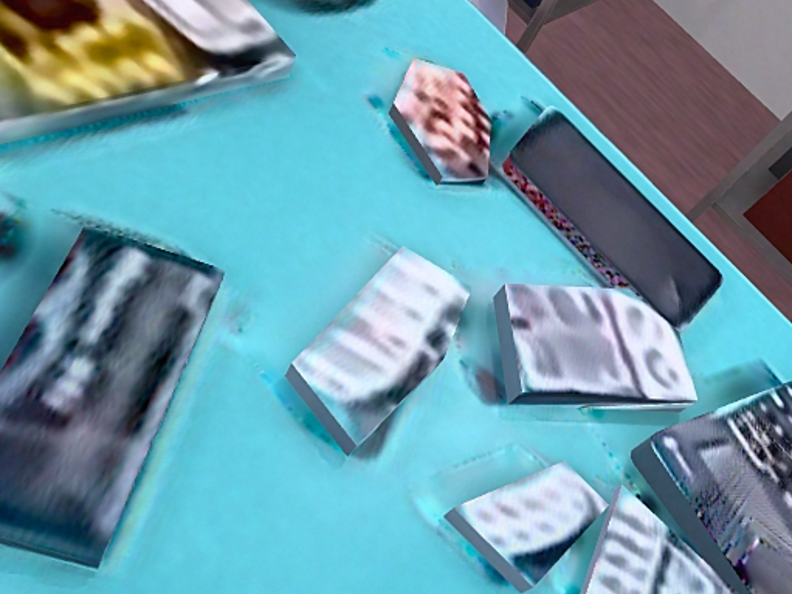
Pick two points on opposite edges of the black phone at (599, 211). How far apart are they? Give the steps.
True size ~ 16.0 cm
Edges: (524, 135), (698, 311)
Size in the image = sqrt((698 - 524)**2 + (311 - 135)**2) = 247 px
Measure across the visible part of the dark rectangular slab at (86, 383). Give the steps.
True size ~ 13.6 cm
Edges: (15, 548), (147, 243)
Size in the image = sqrt((147 - 15)**2 + (548 - 243)**2) = 332 px
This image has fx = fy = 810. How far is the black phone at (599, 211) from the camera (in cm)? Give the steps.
Distance from the camera = focal length * true size / size in the image = 810 * 16.0 / 247 = 52.5 cm
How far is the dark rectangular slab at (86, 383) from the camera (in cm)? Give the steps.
Distance from the camera = focal length * true size / size in the image = 810 * 13.6 / 332 = 33.2 cm
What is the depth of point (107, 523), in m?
0.309
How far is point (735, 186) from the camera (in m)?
2.274
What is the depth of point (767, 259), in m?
2.171
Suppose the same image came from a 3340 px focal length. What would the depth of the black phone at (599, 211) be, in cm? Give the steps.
Distance from the camera = focal length * true size / size in the image = 3340 * 16.0 / 247 = 216.4 cm
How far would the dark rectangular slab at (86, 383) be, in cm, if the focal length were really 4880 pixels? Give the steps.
Distance from the camera = focal length * true size / size in the image = 4880 * 13.6 / 332 = 199.9 cm
